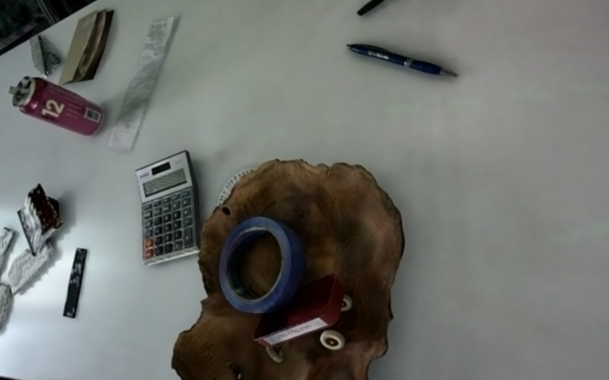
shallower of point <33, 30> and the white paper strip at <136, 105>: The white paper strip at <136, 105>.
the blue tape roll at <235, 250> distance to camera: 15.9 inches.
the crumpled wrapper at <39, 225> depth estimate: 25.6 inches.
nearer of the grey calculator at <163, 199> and the blue pen at <375, 51>: The blue pen.
the magenta soda can at <37, 96> depth from viewpoint: 22.8 inches.
camera range to point <525, 281>: 12.4 inches.
direct distance the white paper strip at <136, 105>–the crumpled wrapper at <39, 225>: 10.8 inches.
distance the blue tape roll at <235, 250> to the magenta soda can at <37, 96>: 17.5 inches.
